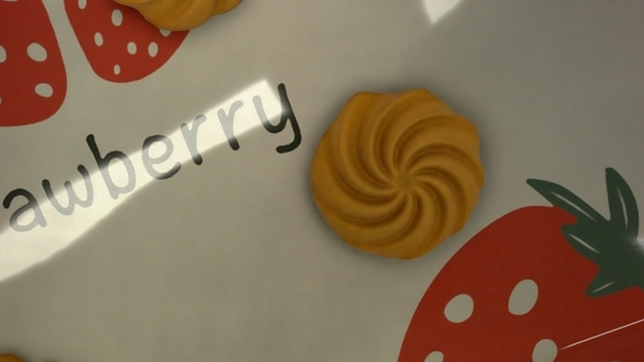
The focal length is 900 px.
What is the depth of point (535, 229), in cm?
22.8
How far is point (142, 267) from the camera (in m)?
0.23
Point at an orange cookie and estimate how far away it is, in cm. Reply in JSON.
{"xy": [379, 199], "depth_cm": 21.2}
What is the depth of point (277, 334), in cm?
23.4
